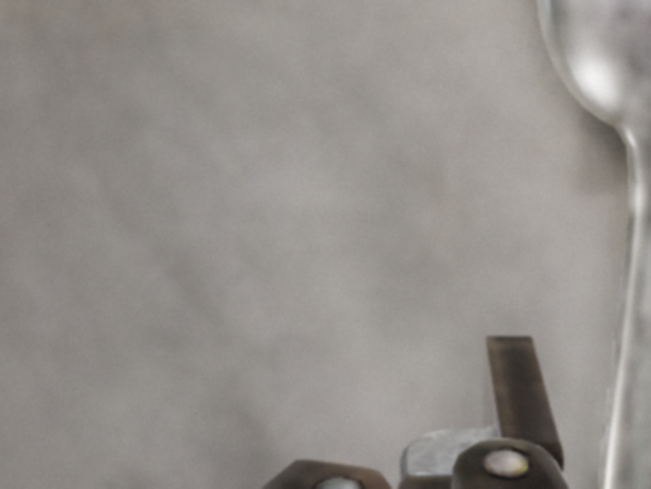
range to point 593,426 from gripper tips (cm): 4
